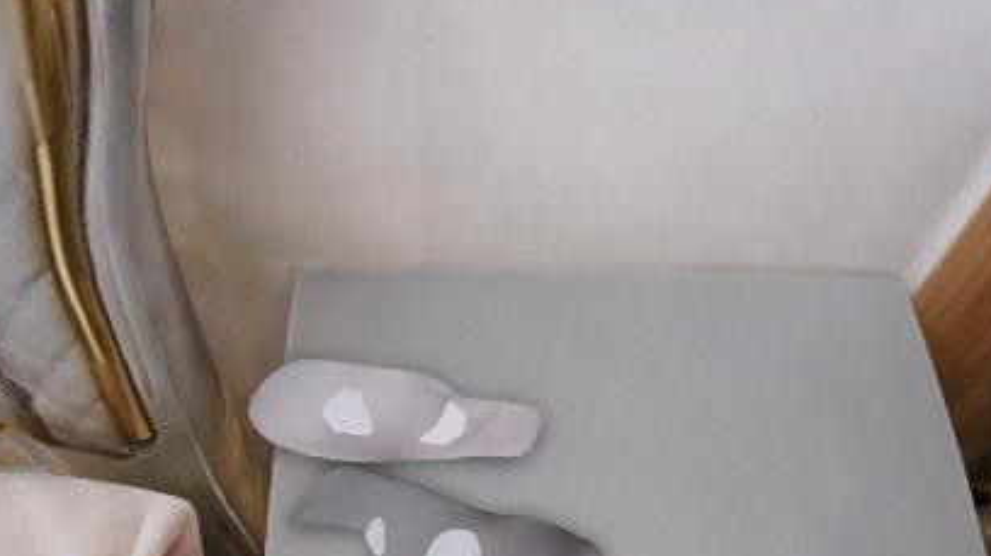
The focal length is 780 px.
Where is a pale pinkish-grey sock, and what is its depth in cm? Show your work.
Location: (397, 423)
Opposite edges: (252, 399), (536, 437)
Size in the image = sqrt((536 - 252)^2 + (437 - 399)^2) = 287 px
Actual size: about 16.1 cm
Distance from the camera = focal length * actual size / size in the image = 780 * 16.1 / 287 = 43.8 cm
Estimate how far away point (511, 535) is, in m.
0.395
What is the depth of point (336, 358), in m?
0.459
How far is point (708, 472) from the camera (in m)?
0.421
